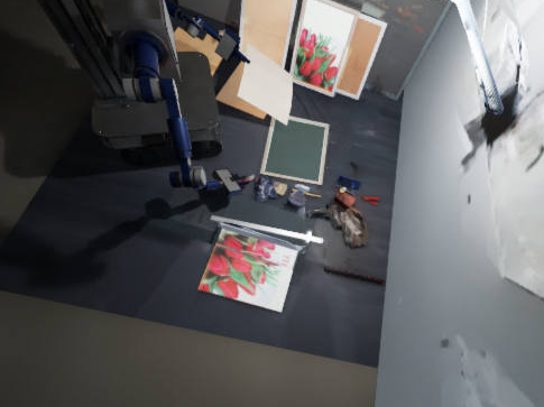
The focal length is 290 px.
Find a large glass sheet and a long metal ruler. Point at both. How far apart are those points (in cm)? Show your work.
Large glass sheet: at (250, 207), depth ≈ 164.5 cm
Long metal ruler: at (274, 230), depth ≈ 161.8 cm
Gap in the image plane ≈ 19.0 cm
Depth gap = 164.5 - 161.8 = 2.7 cm
Straight-line distance = √(gap in the image plane² + depth gap²) = √(19.0² + 2.7²) = 19.2 cm
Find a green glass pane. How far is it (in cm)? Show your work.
Location: (303, 157)
Edge pixels: (270, 144), (321, 153)
Size in pixels = √((321 - 270)² + (153 - 144)²) = 52 px
True size ≈ 33.6 cm
Depth = focal length · true size / size in pixels = 290 · 33.6 / 52 = 187.4 cm
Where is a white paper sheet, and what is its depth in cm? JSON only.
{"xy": [256, 89], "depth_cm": 167.5}
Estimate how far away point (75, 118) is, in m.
1.668
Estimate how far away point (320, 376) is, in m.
1.397
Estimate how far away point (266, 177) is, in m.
1.720
